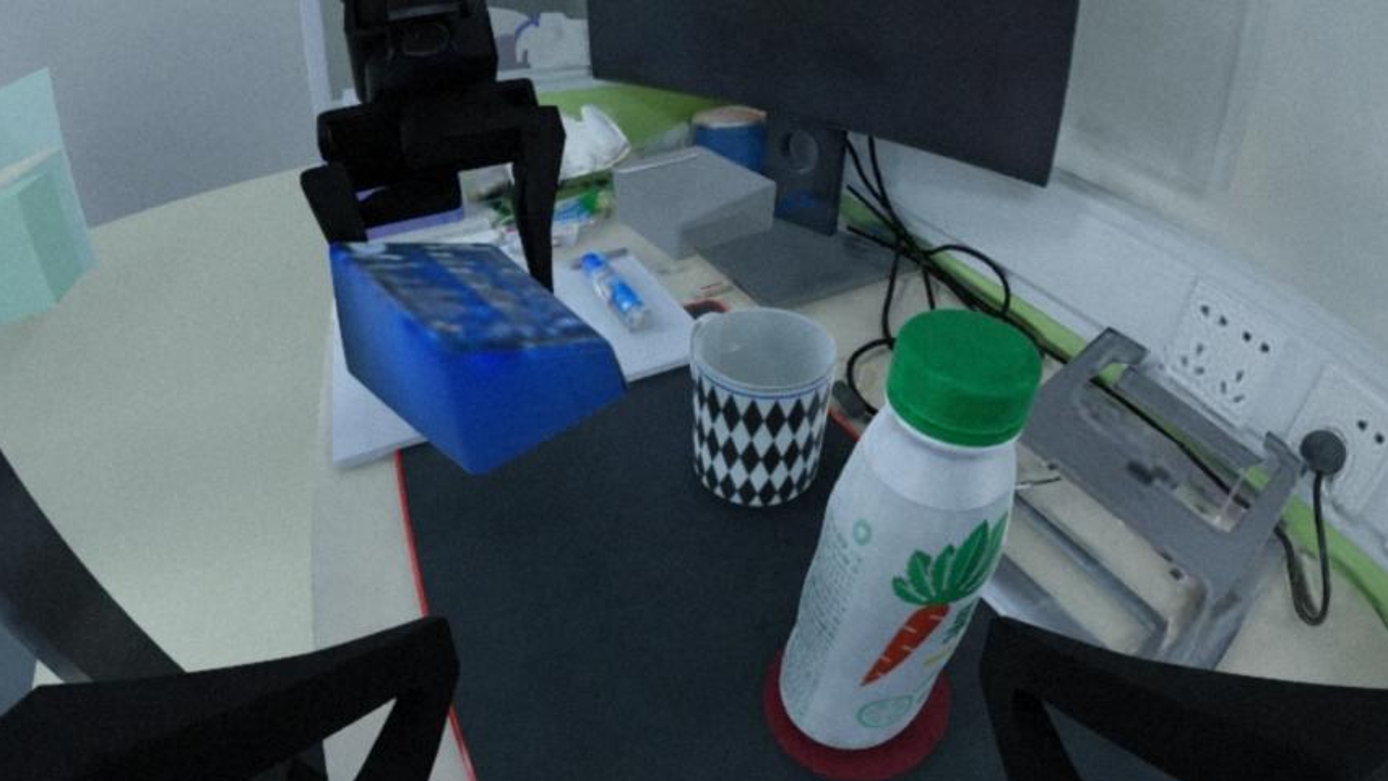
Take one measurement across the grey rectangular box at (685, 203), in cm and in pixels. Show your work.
Physical span ≈ 18.1 cm
Endpoints: (620, 220), (773, 181)
Span in the image = sqrt((773 - 620)^2 + (220 - 181)^2) = 158 px
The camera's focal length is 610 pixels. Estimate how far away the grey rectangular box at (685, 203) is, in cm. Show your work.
Distance from the camera = focal length * physical span / span in the image = 610 * 18.1 / 158 = 69.9 cm
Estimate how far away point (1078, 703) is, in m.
0.063
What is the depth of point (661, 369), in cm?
45.6
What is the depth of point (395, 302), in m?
0.182
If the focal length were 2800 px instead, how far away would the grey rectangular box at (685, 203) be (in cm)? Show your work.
Distance from the camera = focal length * physical span / span in the image = 2800 * 18.1 / 158 = 320.8 cm
